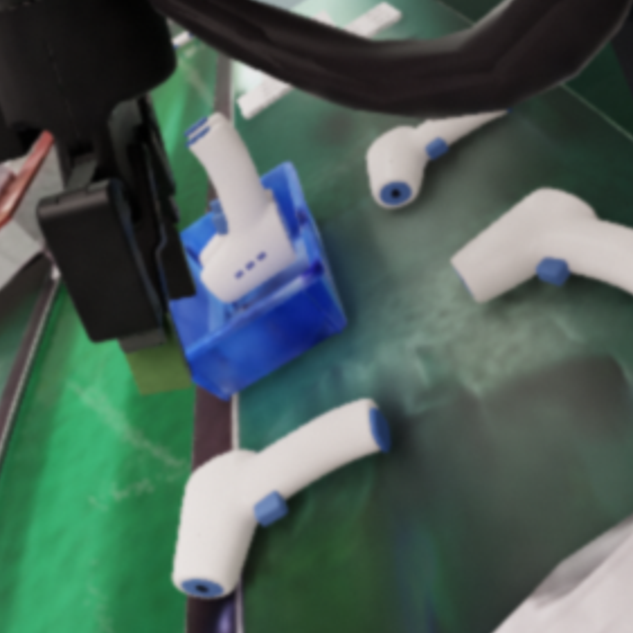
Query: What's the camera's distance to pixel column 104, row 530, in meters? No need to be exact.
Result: Roughly 0.56 m.
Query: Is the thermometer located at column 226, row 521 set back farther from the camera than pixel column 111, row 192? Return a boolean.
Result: True
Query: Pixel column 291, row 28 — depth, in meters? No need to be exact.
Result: Roughly 0.21 m.
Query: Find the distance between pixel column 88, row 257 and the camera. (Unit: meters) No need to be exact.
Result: Roughly 0.23 m.
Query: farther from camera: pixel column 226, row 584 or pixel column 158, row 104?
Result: Pixel column 158, row 104.
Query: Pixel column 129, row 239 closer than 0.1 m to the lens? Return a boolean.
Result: False
